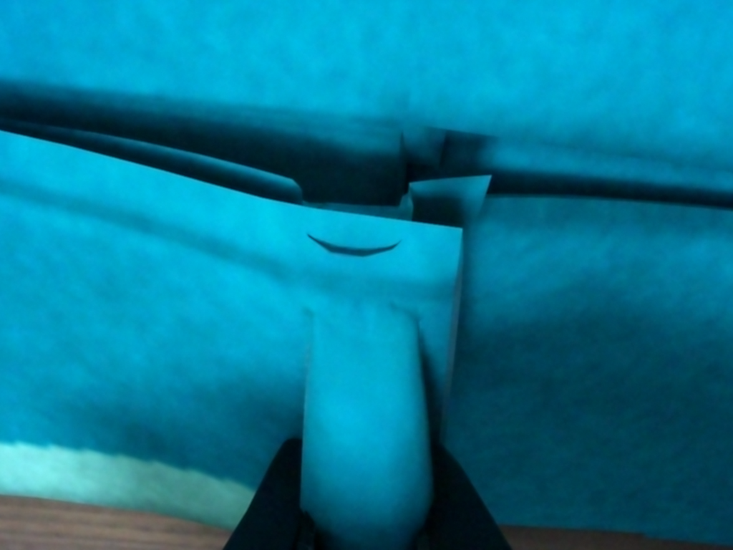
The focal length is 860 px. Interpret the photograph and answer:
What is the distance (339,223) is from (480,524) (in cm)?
3.1

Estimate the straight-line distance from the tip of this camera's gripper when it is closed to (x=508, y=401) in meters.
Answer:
0.038

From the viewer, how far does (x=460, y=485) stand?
0.087m

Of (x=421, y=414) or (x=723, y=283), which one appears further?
(x=723, y=283)

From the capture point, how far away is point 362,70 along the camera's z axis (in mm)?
100

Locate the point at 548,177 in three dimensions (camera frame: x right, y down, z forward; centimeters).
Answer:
(2.5, -1.3, 11.6)

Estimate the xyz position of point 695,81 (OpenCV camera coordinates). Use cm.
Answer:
(3.9, -2.3, 10.1)

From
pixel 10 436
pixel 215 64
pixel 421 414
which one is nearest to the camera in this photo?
pixel 421 414

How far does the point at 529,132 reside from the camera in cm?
10.6

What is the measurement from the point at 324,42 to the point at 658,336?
63mm

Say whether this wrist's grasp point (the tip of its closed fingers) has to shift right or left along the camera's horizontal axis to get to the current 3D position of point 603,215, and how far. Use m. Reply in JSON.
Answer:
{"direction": "right", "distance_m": 0.029}

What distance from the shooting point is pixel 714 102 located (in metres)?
0.103

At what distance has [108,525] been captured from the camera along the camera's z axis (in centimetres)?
18.0

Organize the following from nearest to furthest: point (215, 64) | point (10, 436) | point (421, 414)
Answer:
1. point (421, 414)
2. point (215, 64)
3. point (10, 436)

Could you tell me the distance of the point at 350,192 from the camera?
11.1 centimetres

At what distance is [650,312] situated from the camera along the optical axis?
0.387 ft

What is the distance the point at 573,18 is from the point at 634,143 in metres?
0.019

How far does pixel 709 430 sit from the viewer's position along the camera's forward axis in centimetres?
14.0

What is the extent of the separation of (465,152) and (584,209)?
0.018 metres

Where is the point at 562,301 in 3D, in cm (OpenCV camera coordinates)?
(2.6, 0.4, 11.5)

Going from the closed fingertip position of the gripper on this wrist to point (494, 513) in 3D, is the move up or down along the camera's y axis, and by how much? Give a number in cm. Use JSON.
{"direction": "down", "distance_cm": 2.0}

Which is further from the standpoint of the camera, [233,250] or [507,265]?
[507,265]

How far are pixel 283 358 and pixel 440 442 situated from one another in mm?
23

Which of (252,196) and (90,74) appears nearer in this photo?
(252,196)

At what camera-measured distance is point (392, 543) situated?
78 millimetres

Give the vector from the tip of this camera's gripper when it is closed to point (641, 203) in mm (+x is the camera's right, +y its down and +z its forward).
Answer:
(34, -33, 2)

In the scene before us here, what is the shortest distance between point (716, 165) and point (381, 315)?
55mm
